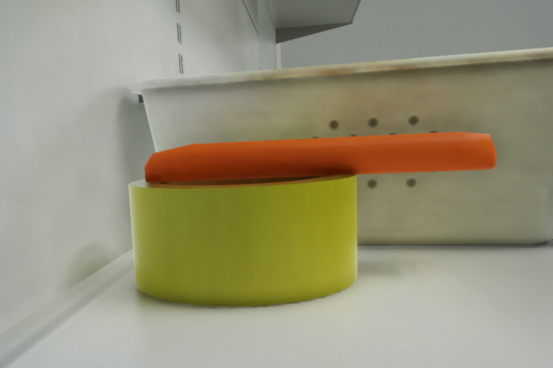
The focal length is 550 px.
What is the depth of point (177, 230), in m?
0.210
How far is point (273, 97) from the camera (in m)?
0.291
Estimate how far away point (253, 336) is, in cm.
17.6
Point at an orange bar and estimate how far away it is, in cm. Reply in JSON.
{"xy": [385, 156], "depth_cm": 22.9}
